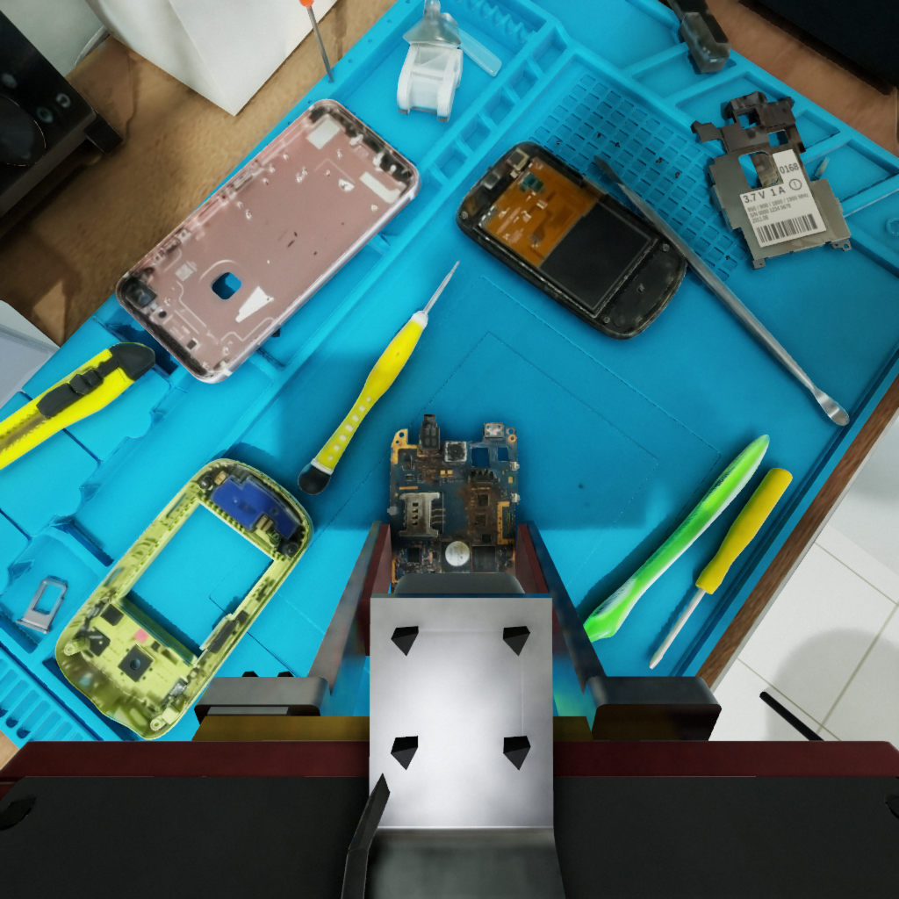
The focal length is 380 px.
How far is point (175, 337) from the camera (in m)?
0.168
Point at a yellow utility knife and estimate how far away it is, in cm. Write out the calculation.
Pixel: (103, 370)
Endpoints: (58, 382), (82, 418)
Apparent size = sqrt((82 - 58)^2 + (418 - 382)^2) = 43 px
Physical size ≈ 1.8 cm
Distance from the camera = focal length * physical size / apparent size = 380 * 1.8 / 43 = 15.9 cm
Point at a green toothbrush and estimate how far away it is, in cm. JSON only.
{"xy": [702, 519], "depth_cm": 15.7}
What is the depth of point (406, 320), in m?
0.180
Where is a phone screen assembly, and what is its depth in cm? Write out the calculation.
Pixel: (542, 208)
Endpoints: (483, 174), (665, 307)
Apparent size = sqrt((665 - 483)^2 + (307 - 174)^2) = 225 px
Physical size ≈ 10.9 cm
Distance from the camera = focal length * physical size / apparent size = 380 * 10.9 / 225 = 18.4 cm
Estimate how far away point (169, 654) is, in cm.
15.8
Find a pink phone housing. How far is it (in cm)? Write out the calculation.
Pixel: (335, 161)
Endpoints: (158, 342), (376, 133)
Apparent size = sqrt((376 - 158)^2 + (342 - 133)^2) = 302 px
Physical size ≈ 14.1 cm
Distance from the camera = focal length * physical size / apparent size = 380 * 14.1 / 302 = 17.7 cm
